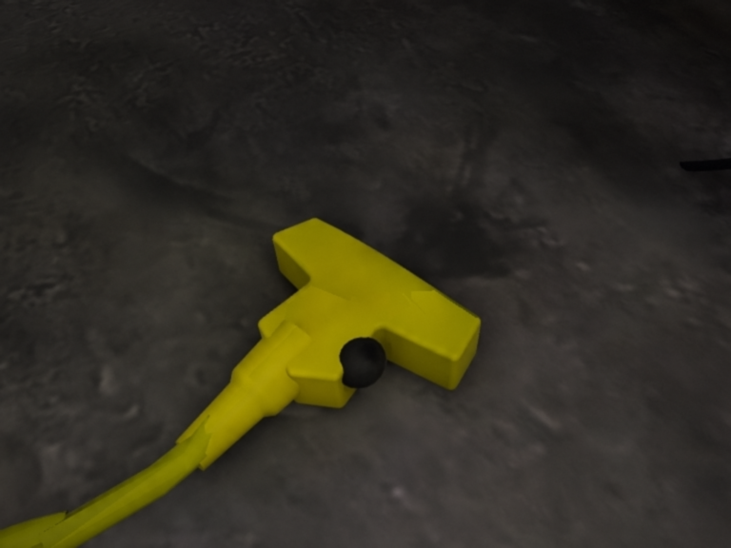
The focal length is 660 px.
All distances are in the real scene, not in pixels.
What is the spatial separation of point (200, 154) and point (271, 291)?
0.399ft

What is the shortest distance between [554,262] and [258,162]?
18.3cm

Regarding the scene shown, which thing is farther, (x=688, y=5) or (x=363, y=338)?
(x=688, y=5)

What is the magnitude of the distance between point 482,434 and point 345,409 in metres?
0.06

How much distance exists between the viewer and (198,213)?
0.37m

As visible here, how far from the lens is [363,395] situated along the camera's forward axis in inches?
11.48

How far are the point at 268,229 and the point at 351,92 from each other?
0.13 meters

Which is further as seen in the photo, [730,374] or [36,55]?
[36,55]

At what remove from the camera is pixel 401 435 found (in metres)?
0.28

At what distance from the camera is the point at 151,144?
41.2cm

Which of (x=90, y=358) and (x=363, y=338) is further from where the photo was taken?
(x=90, y=358)

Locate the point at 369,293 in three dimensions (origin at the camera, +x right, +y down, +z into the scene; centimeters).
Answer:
(0.2, 0.9, 29.3)

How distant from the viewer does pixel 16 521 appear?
26.3 centimetres

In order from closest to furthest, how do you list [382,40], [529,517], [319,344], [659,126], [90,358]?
[529,517] → [319,344] → [90,358] → [659,126] → [382,40]

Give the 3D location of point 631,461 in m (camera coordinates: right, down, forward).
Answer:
(0.108, 0.076, 0.266)

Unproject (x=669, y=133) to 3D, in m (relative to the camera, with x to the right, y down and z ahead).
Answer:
(0.183, -0.084, 0.394)

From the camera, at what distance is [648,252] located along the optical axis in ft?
1.10

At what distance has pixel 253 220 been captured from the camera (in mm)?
365

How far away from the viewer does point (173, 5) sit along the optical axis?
523 mm

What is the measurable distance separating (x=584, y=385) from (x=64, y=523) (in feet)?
0.70

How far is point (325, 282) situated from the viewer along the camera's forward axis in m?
0.30

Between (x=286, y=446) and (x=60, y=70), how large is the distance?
34.5cm

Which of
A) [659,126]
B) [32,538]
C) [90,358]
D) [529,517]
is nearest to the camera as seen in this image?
[32,538]
